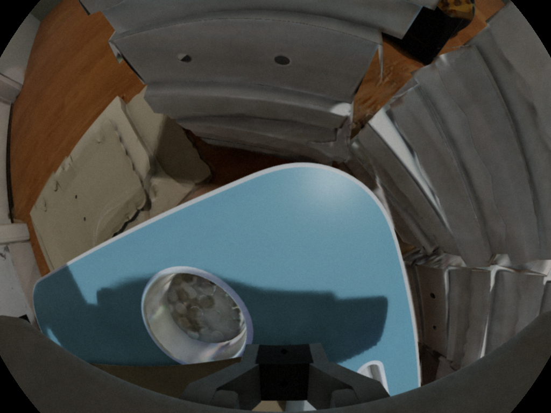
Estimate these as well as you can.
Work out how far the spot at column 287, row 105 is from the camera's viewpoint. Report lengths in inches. Somewhere near 6.7 in.
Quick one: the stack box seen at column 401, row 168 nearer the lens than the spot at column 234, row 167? Yes
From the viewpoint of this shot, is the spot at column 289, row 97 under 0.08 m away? No
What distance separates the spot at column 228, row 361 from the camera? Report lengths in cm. Maybe 11.7 cm.
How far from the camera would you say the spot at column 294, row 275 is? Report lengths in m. Somewhere near 0.120 m.
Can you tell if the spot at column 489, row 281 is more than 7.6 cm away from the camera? Yes
